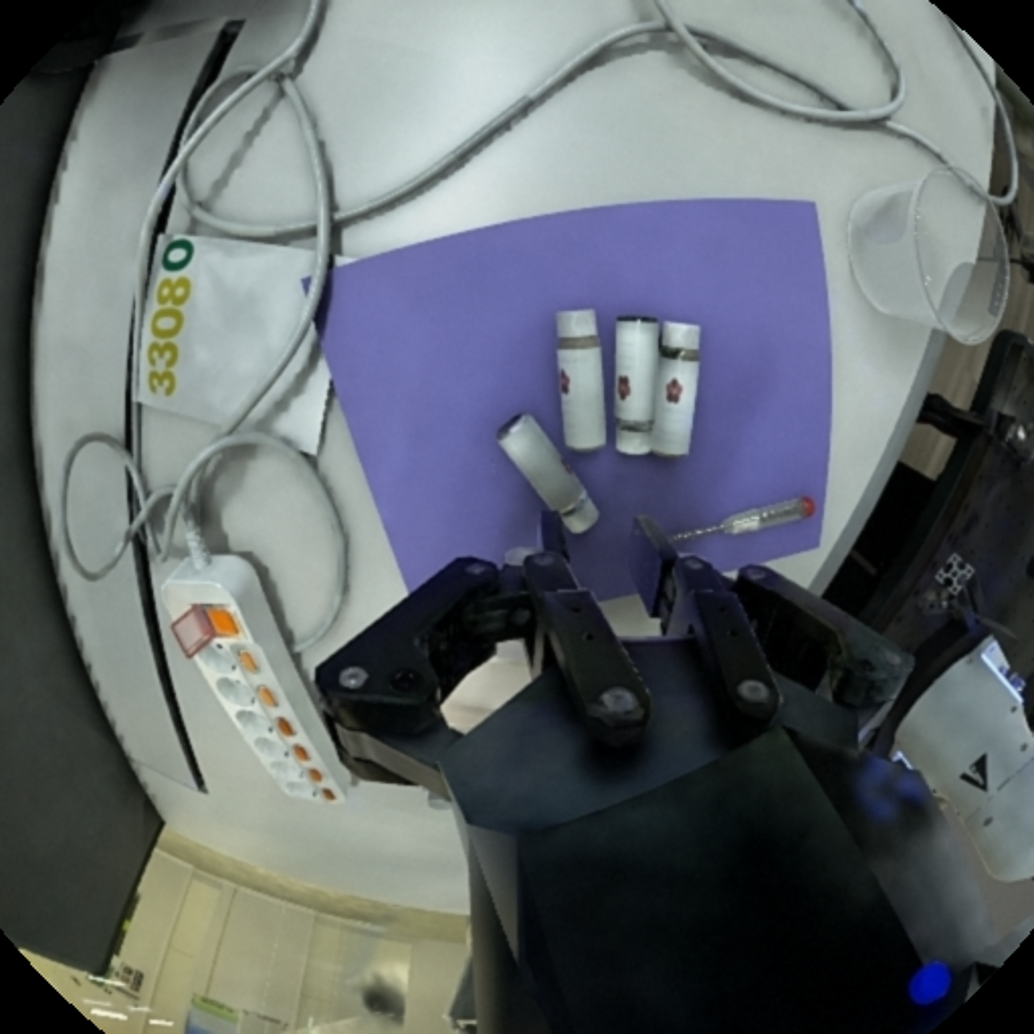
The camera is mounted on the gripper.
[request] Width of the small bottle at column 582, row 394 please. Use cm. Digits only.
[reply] 2.3
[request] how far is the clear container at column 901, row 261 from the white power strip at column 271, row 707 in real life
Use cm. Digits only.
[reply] 54.6
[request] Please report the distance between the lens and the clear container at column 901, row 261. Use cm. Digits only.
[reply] 16.5
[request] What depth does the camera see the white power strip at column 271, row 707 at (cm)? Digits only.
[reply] 31.9
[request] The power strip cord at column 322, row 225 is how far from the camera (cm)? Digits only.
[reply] 19.5
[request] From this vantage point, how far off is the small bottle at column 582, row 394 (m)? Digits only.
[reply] 0.235
